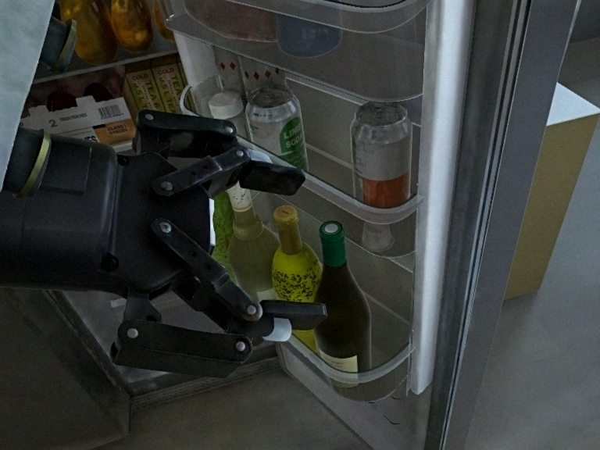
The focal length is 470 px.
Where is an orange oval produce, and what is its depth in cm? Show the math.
Position in the image: (135, 31)
Edge pixels: (114, 27), (152, 23)
Span in pixels = √((152 − 114)² + (27 − 23)²) = 38 px
True span ≈ 6.7 cm
Distance = focal length × true span / span in pixels = 470 × 6.7 / 38 = 82.9 cm
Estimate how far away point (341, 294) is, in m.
0.555
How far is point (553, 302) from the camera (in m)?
1.497
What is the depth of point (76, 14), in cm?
79.9
